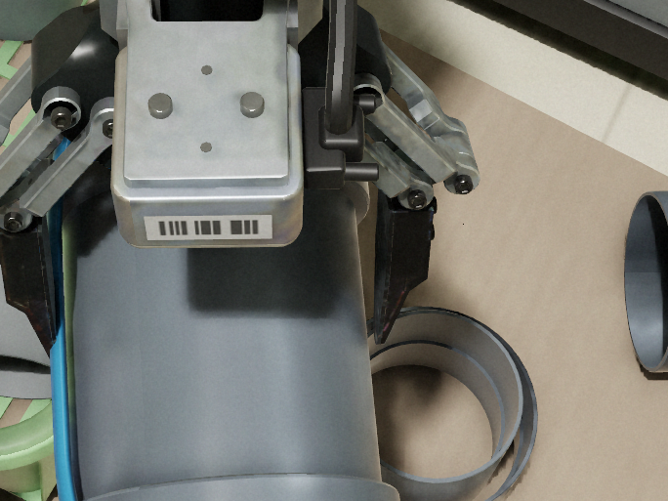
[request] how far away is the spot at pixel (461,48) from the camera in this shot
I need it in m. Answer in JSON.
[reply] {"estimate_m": 1.042}
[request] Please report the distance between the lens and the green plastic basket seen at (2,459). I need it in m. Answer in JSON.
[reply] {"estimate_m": 0.615}
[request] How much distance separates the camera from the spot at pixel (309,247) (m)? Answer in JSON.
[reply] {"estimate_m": 0.473}
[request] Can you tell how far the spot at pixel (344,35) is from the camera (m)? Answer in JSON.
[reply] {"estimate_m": 0.347}
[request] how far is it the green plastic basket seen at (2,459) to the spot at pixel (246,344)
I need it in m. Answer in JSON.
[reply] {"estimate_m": 0.200}
